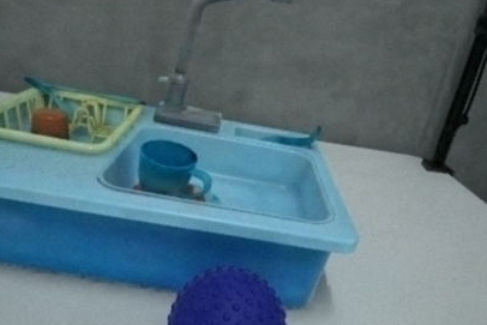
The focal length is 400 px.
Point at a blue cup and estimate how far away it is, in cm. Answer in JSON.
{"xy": [172, 169], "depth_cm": 36.4}
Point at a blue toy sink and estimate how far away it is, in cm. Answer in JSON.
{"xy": [44, 187], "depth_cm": 31.4}
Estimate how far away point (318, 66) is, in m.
0.837
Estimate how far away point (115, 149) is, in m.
0.406
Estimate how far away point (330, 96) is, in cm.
85.7
